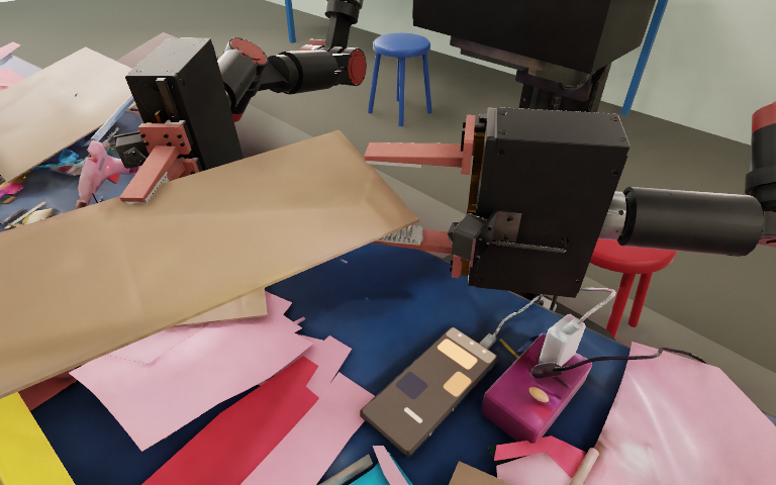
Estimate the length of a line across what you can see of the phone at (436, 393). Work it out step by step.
True size ≈ 6.8 cm
Edge pixels: (407, 366), (453, 409)
Size in the image = √((453 - 407)² + (409 - 366)²) = 63 px
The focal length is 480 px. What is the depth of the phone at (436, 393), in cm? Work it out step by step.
Distance = focal length × true size / size in the image = 480 × 6.8 / 63 = 51.8 cm
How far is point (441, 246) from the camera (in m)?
0.39
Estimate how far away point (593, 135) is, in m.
0.30
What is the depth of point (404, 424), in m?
0.48
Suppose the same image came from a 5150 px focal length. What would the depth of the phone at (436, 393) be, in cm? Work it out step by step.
Distance = focal length × true size / size in the image = 5150 × 6.8 / 63 = 555.9 cm
